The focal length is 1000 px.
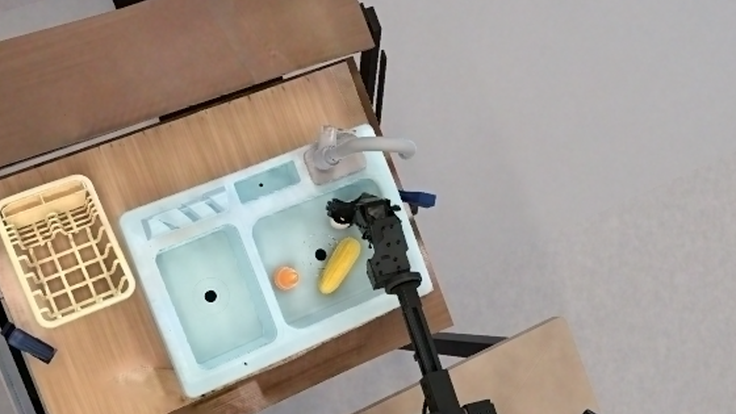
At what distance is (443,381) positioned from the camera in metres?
1.183

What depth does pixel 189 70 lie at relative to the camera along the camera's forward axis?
1359 mm

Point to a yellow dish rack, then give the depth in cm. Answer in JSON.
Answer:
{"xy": [71, 197], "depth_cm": 133.1}

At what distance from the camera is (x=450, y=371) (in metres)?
1.567

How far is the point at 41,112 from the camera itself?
1286mm

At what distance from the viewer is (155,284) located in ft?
4.314

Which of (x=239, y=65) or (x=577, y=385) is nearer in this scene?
(x=239, y=65)

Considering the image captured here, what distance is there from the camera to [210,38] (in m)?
1.373

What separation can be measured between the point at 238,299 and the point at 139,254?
0.542 feet

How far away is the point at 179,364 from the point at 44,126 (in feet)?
1.167

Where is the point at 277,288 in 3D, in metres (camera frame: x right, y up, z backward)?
(-0.129, -0.117, -1.432)

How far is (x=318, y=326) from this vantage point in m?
1.389

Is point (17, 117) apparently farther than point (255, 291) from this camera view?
No

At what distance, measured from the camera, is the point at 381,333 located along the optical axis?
1521 millimetres

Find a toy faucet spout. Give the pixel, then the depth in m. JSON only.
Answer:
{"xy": [352, 146], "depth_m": 1.266}

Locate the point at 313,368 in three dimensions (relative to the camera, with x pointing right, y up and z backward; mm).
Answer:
(-81, -239, -1479)

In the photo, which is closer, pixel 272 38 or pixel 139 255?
pixel 139 255

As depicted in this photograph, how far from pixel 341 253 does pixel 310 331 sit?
127mm

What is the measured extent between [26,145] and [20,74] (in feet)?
0.302
